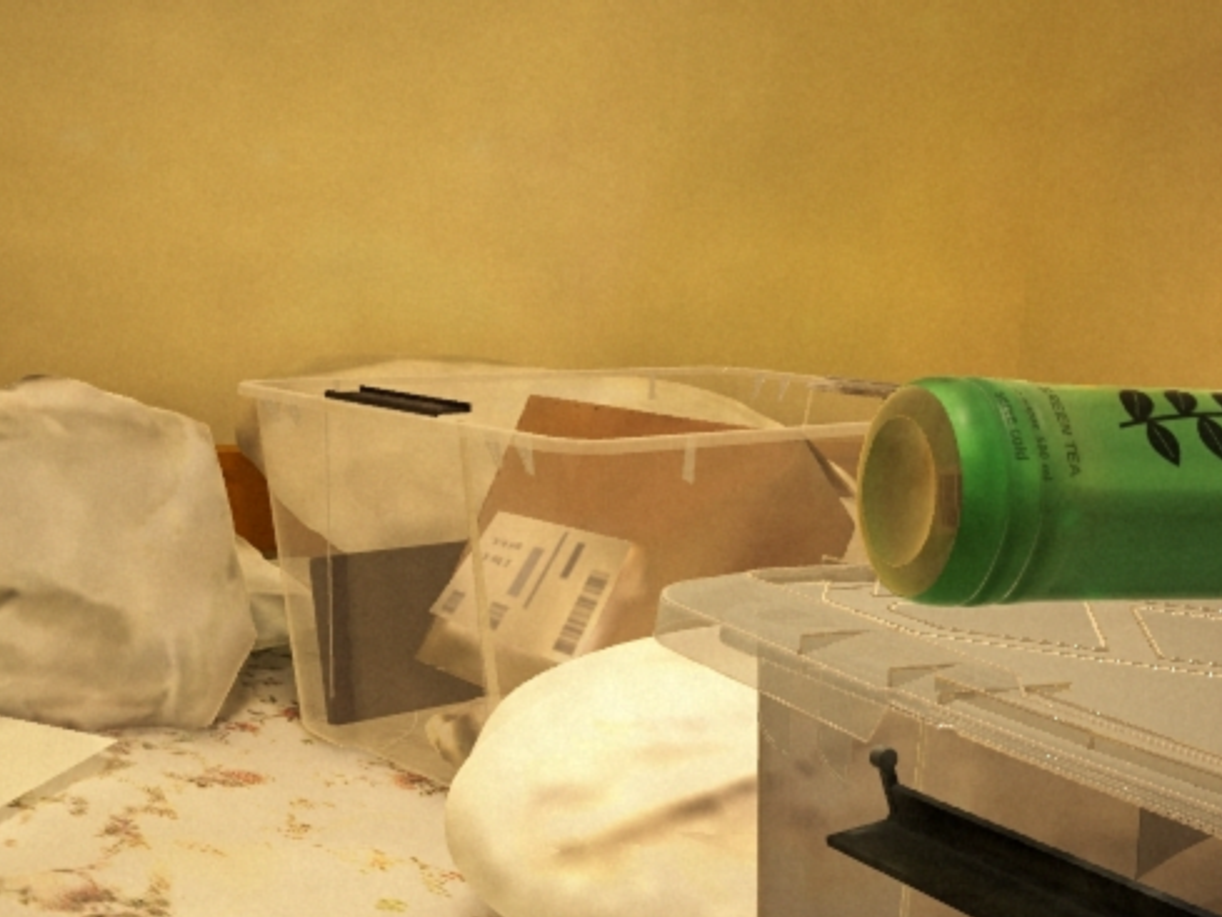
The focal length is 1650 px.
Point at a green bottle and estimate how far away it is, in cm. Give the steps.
Position in the image: (1058, 468)
Edges: (1117, 387), (1117, 599)
Apparent span = 599 - 387 = 212 px
Real span ≈ 5.9 cm
Distance from the camera = focal length × real span / apparent span = 1650 × 5.9 / 212 = 45.9 cm
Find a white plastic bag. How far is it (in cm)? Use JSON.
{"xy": [96, 543], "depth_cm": 115.6}
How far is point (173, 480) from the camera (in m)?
1.186
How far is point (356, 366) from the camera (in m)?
1.748
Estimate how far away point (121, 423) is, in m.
1.168
